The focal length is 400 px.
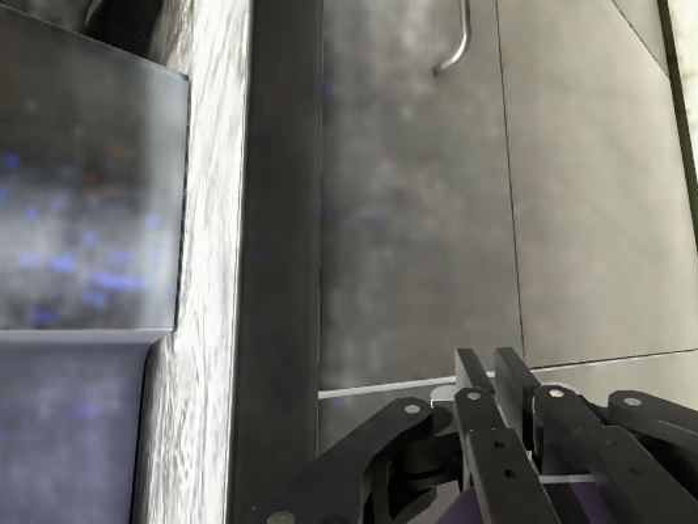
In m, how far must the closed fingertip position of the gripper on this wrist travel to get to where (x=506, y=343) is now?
0.113

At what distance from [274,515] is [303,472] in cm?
1.3

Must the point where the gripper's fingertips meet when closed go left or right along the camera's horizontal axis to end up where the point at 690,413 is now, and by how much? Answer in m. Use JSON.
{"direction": "right", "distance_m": 0.033}

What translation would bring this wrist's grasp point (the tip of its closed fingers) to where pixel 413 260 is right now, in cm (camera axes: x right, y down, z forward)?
(-1.9, -4.6, 6.0)

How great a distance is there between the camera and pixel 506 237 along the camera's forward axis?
27.9 centimetres

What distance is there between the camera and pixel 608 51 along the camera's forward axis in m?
0.492

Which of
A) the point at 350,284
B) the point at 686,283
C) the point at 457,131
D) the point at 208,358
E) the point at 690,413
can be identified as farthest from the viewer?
the point at 686,283

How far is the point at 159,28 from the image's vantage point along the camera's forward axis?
13.75 inches

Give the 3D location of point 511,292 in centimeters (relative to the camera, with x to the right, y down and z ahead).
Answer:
(11.4, 2.2, 27.3)

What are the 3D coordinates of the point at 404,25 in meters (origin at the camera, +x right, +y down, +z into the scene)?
(0.034, -0.146, 0.245)

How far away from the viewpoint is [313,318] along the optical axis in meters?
0.165

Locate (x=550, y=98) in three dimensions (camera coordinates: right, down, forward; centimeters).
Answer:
(18.9, -15.2, 36.2)

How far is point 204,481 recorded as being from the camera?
151 mm

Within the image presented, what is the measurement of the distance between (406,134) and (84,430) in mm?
242

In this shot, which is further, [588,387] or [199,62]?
[588,387]

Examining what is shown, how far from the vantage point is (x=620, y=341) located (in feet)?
1.245

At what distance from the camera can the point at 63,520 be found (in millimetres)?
216

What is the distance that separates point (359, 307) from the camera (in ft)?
0.631

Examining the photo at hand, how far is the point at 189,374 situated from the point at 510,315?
20.1 centimetres

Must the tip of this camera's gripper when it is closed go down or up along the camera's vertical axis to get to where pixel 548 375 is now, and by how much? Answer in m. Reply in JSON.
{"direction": "down", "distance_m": 0.039}

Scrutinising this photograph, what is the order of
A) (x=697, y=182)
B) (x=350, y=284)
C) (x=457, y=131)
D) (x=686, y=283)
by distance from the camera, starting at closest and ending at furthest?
(x=350, y=284) → (x=457, y=131) → (x=686, y=283) → (x=697, y=182)

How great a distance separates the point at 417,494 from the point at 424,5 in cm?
28.0

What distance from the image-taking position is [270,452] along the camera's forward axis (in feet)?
0.479

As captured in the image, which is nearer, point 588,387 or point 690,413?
point 690,413

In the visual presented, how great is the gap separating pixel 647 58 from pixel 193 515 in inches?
32.70

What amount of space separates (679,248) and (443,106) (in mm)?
540

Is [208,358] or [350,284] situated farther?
[350,284]
